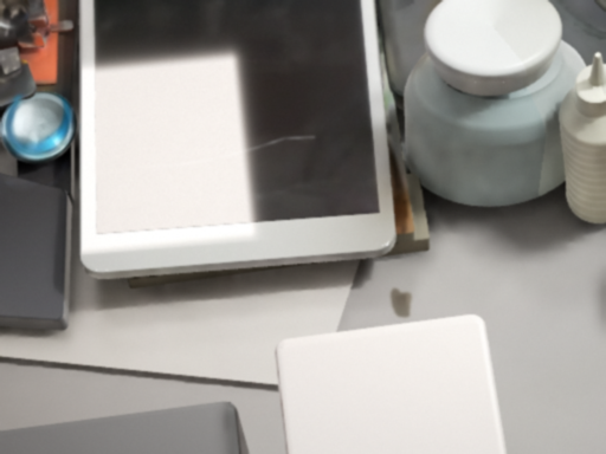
Question: How far off is the point at <66, 161> from whoever took this picture (inches)?
Answer: about 39.0 in

Question: What is the depth value of the blue rimmed lid at <52, 116> (inches)?
Answer: about 38.9 in

Question: dist the blue rimmed lid at <52, 116> to the point at <488, 170> (inches)?
Answer: about 8.0 in

Question: Can you tell how far the point at <401, 228> is from the camera (inches)?
Answer: about 37.5 in

Question: I'm wondering how far the point at <587, 90> is from the point at <387, 420>. Use inches.
Answer: about 7.3 in

Question: I'm wondering how far the point at <66, 161> is from the point at <159, 323>. Use inches.
Answer: about 3.6 in

Question: The point at <91, 82> and the point at <401, 228>: distance (inches)?
Answer: about 6.3 in

Question: What's the range from the camera to the point at <587, 90> (inches)?
Answer: about 34.3 in

